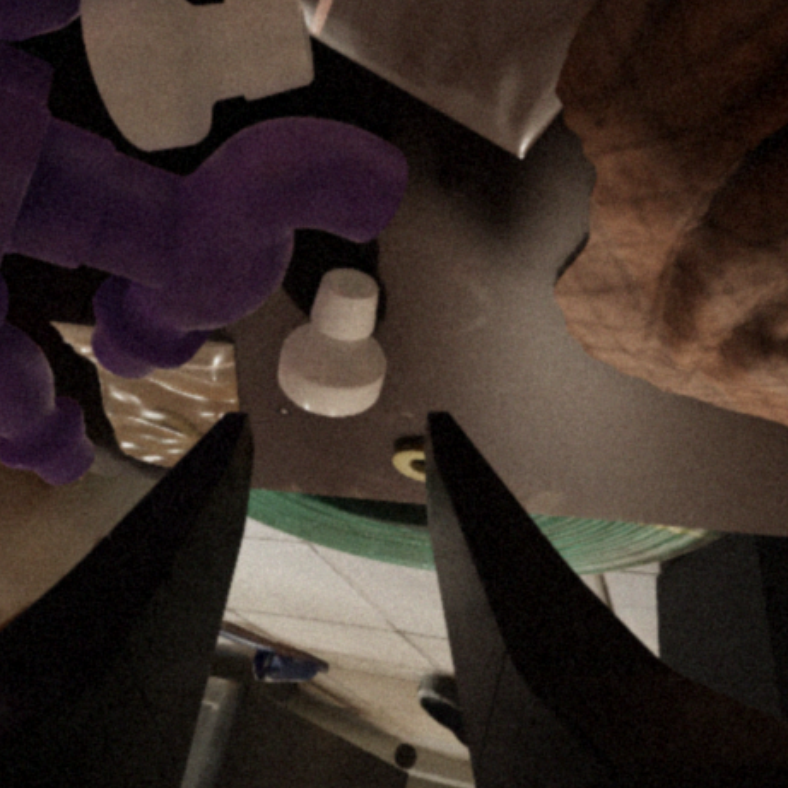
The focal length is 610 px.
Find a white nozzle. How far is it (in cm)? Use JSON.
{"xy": [154, 31], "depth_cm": 8.1}
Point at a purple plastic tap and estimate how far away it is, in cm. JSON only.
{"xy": [2, 376], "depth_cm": 15.8}
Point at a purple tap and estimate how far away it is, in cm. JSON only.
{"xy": [48, 209], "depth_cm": 9.4}
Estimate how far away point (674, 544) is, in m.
0.218
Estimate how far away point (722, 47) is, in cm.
7.4
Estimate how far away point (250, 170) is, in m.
0.094
